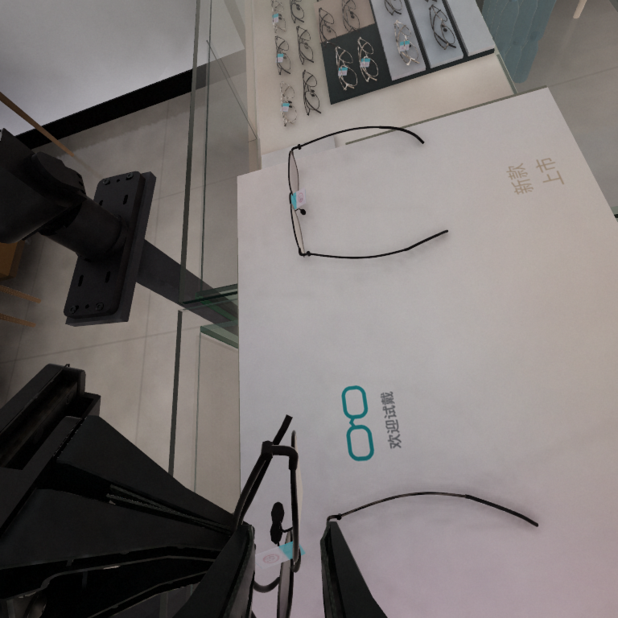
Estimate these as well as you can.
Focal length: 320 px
| range to the spectacles located at column 286, row 558 from gripper tips | 39 mm |
| horizontal and vertical end effector correction for the spot at pixel column 58, row 368 | left by 101 mm, up by 44 mm |
| end effector centering move for the spot at pixel column 76, row 404 | left by 103 mm, up by 23 mm |
| L/R of the spot at pixel column 368, row 460 w.r.t. gripper | right |
